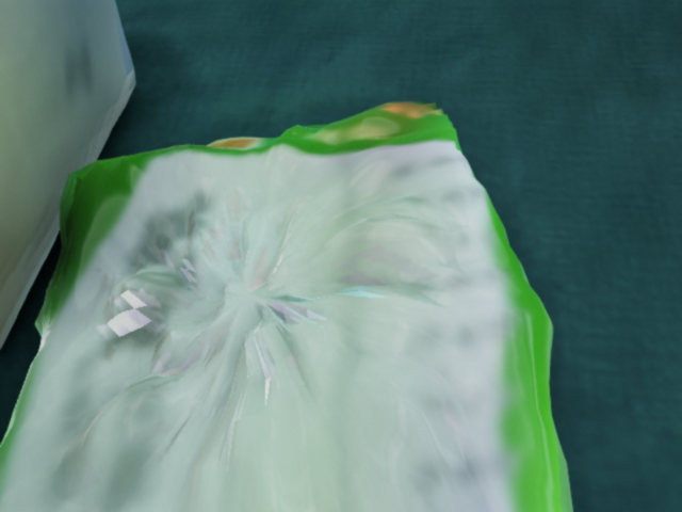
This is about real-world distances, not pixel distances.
point x=198, y=242 / point x=562, y=473 distance ... 6.7 centimeters.
deeper of point x=198, y=242 and point x=562, y=473 ... Point x=198, y=242.
est. distance point x=507, y=37 to point x=243, y=342 ... 14.5 centimeters.
far object point x=507, y=37 vs point x=243, y=342 ... Point x=507, y=37.
further back: point x=171, y=473 or point x=562, y=385 ... Point x=562, y=385.
camera depth of point x=505, y=284 ... 7.9 centimeters.
Euclidean distance point x=505, y=284 to point x=562, y=385 ... 4.4 centimeters.
